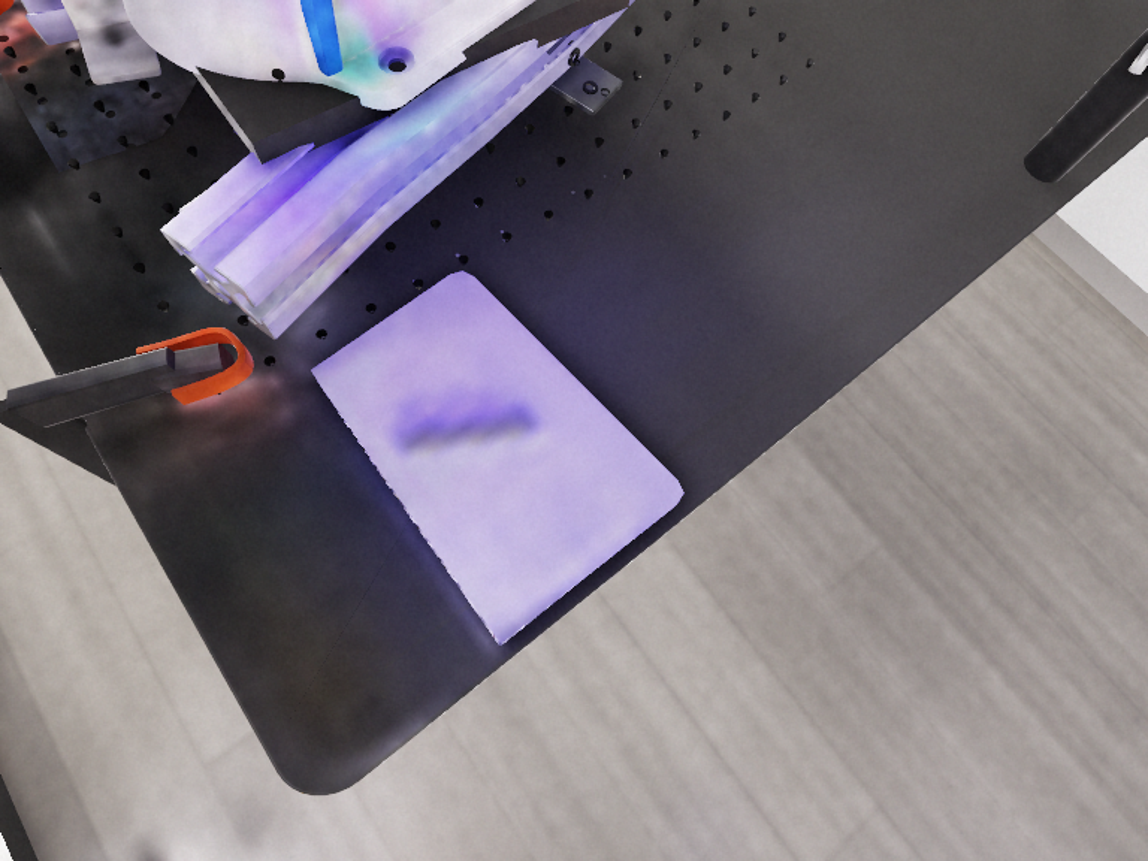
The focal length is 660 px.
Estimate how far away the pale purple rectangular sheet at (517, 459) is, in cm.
31.5
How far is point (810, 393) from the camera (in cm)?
33.4
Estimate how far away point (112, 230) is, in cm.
31.8
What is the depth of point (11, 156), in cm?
34.3
